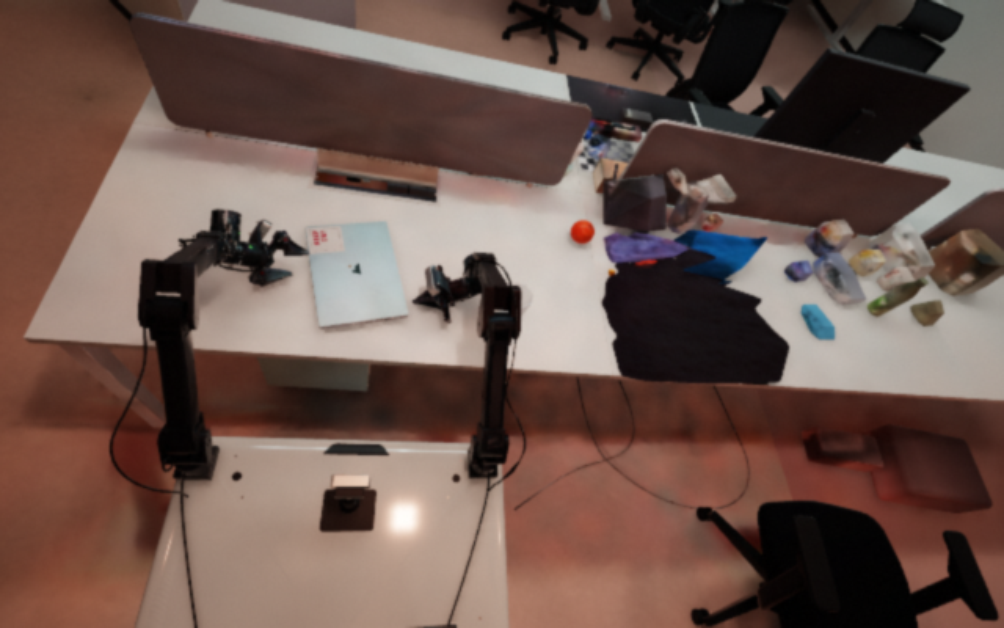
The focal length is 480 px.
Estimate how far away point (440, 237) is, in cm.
147.3
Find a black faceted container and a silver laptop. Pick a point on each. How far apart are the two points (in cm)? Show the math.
Black faceted container: pixel (629, 198), depth ≈ 159.2 cm
Silver laptop: pixel (342, 259), depth ≈ 132.3 cm
Difference in the image plane ≈ 88.6 cm
Depth difference = 159.2 - 132.3 = 26.9 cm
Total distance = sqrt(difference in the image plane^2 + depth difference^2) = sqrt(88.6^2 + 26.9^2) = 92.6 cm
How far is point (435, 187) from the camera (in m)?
1.58
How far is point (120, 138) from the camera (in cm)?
225.9
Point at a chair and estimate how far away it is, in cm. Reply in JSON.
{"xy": [855, 559], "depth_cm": 163.1}
